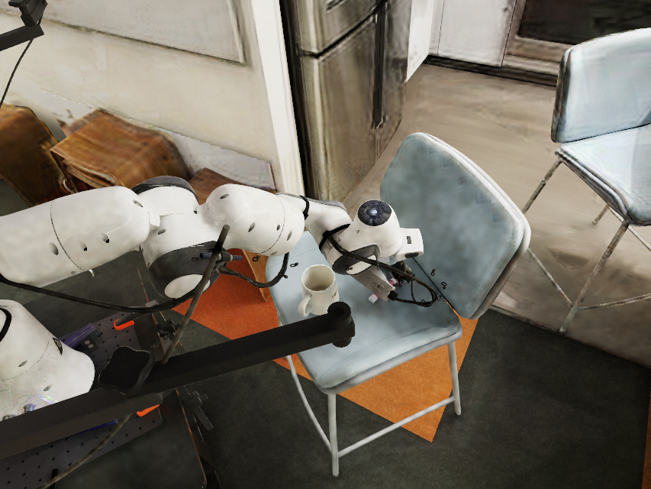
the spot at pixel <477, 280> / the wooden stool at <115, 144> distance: 1.6 m
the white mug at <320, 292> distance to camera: 1.1 m
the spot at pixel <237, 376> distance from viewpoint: 1.7 m
